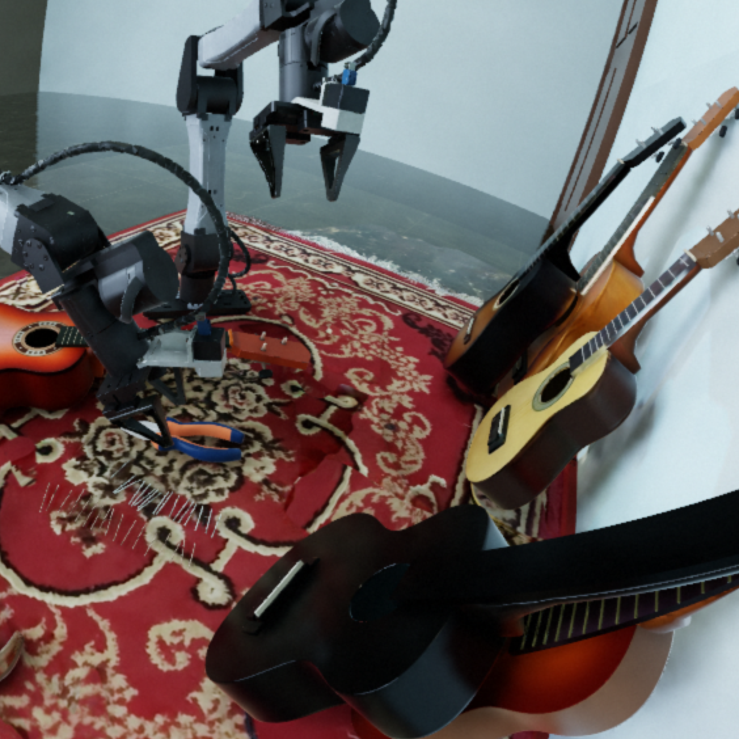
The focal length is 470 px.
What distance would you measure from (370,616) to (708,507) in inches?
10.71

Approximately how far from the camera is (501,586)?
0.685 feet

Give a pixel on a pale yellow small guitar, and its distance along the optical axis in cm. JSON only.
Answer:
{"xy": [586, 371], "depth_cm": 51.1}

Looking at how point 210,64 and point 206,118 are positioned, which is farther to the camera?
point 206,118

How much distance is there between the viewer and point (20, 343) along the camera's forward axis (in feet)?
1.64

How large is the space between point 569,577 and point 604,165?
1.77m

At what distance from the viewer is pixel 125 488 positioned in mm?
469

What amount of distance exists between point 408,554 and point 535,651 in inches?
4.30

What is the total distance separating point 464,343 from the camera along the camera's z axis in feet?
2.52

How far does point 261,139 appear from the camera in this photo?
17.79 inches

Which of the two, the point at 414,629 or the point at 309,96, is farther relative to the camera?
the point at 309,96

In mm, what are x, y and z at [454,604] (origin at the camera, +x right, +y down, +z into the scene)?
(47, 124, 226)

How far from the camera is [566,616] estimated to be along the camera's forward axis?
23.9cm

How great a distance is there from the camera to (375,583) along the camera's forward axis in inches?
15.18

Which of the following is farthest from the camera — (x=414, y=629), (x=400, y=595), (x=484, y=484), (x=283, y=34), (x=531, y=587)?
(x=484, y=484)

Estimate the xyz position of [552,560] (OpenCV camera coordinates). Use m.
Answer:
(0.089, 0.091, 0.202)

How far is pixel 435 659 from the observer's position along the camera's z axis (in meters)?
0.21

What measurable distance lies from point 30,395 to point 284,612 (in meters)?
0.44

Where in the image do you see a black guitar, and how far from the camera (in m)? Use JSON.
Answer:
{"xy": [380, 637], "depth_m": 0.235}
